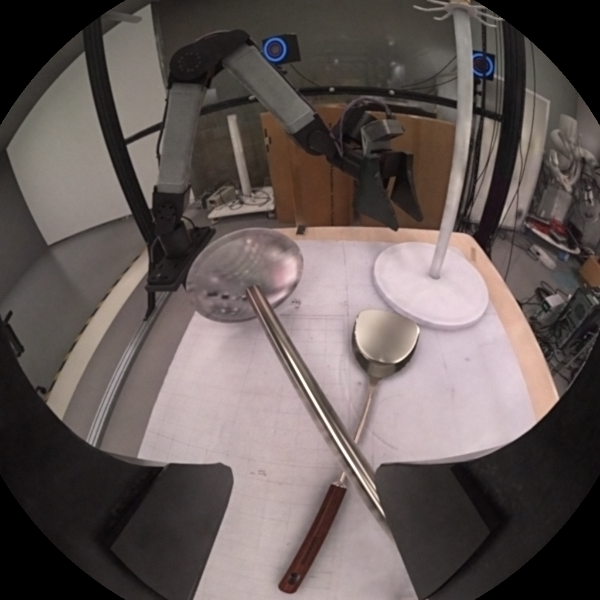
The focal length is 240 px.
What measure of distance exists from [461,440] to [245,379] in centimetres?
26.4

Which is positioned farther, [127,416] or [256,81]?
[127,416]

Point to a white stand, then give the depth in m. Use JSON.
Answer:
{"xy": [406, 275], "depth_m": 0.361}

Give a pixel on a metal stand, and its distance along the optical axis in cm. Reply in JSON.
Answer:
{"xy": [272, 262], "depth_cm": 26.6}

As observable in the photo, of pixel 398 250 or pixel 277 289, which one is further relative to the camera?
pixel 398 250

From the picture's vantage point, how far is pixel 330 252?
1.450 ft

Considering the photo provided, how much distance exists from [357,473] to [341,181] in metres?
1.65

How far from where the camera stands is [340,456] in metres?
0.14

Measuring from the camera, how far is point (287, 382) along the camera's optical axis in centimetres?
26.8

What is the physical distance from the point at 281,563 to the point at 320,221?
5.040ft

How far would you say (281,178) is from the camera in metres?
1.65

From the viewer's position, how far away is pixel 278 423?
0.23 metres

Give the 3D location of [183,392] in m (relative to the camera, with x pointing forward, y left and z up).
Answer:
(0.265, 0.149, -0.118)

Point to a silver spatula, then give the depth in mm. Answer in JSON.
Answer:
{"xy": [396, 334], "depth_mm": 274}

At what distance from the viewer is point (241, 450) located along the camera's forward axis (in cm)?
21.2

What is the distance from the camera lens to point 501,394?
0.21 m

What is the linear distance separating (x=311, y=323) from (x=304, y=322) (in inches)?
0.40

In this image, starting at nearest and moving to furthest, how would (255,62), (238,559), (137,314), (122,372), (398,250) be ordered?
(238,559)
(255,62)
(398,250)
(122,372)
(137,314)

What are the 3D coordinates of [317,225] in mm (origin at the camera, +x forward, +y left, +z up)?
(1456, -113, 471)

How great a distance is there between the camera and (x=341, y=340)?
0.30m
